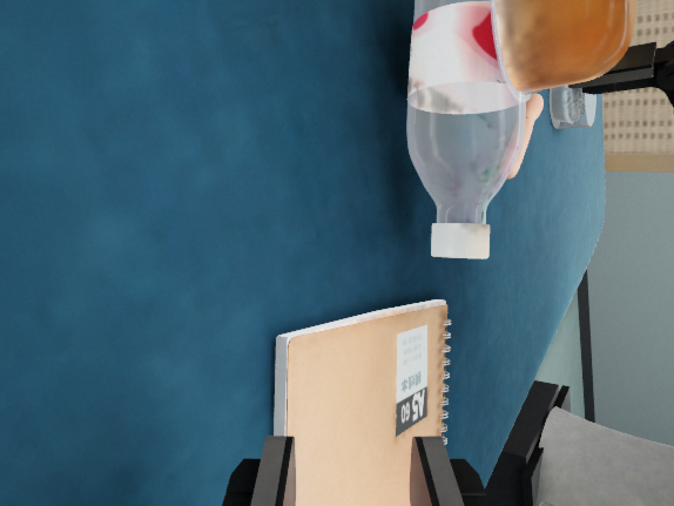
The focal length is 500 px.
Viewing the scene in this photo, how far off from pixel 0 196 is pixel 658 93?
935mm

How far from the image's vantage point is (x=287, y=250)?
20.9 centimetres

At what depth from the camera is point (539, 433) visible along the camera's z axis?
0.553 m

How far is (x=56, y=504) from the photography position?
5.43 inches

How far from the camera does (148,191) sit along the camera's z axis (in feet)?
0.512

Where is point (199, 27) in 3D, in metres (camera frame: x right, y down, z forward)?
(-0.046, -0.076, 0.169)

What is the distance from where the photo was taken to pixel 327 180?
0.228 meters

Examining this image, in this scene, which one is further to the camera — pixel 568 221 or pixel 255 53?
pixel 568 221

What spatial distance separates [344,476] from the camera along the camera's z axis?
0.773ft

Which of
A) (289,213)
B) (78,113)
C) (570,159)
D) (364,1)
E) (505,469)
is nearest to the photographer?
(78,113)

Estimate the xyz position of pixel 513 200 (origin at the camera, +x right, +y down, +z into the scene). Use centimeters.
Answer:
(15.6, -4.7, 44.5)

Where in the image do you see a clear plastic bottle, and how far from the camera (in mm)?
(447, 237), 262 mm

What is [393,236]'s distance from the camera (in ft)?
0.915

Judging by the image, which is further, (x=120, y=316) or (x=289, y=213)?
(x=289, y=213)

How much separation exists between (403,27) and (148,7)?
6.45 inches

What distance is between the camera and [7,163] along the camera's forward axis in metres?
0.125

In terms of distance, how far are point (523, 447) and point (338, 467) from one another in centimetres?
36.8

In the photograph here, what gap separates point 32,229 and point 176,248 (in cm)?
4.4
